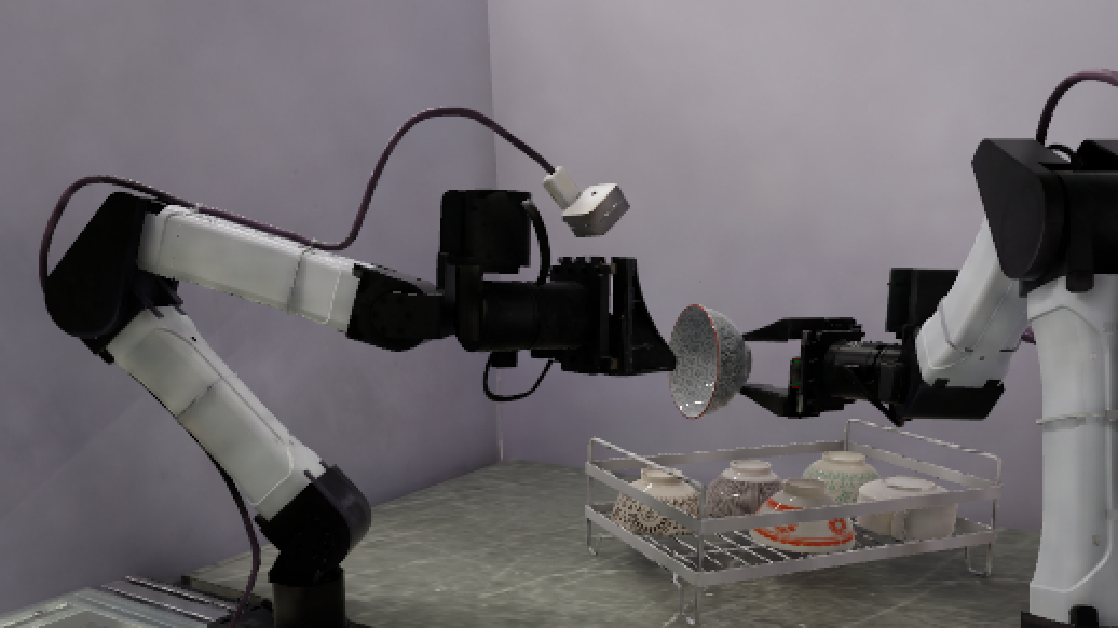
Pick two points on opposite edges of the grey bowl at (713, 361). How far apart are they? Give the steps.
True span ≈ 10.3 cm
Opposite edges: (710, 309), (710, 413)
Apparent span = 413 − 309 = 104 px
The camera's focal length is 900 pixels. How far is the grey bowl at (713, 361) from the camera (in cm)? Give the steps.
Depth = focal length × true span ÷ apparent span = 900 × 10.3 ÷ 104 = 89.1 cm
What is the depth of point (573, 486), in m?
1.409
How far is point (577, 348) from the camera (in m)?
0.779
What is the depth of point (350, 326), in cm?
71.3
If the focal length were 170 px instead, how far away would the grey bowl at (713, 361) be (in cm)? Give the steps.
Depth = focal length × true span ÷ apparent span = 170 × 10.3 ÷ 104 = 16.8 cm
